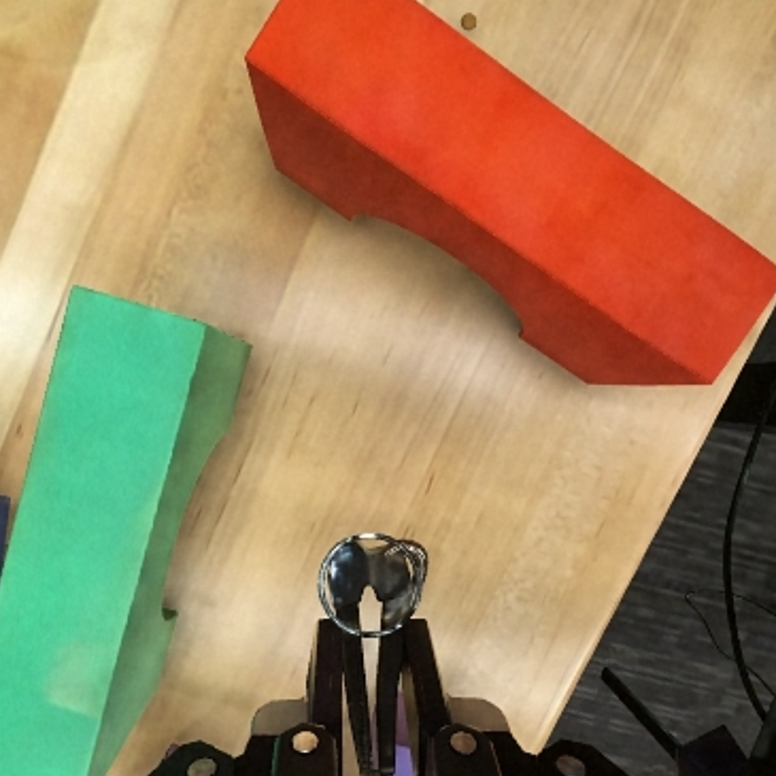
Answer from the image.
| alignment offset from the gripper's centerline to the red arch block at column 487, row 139 (centimetres; use signs: + is right and down) | [2.9, -13.1] |
| the red arch block at column 487, row 139 forward offset from the jaw tips along the gripper's pointing direction (centimetres) | 2.9 |
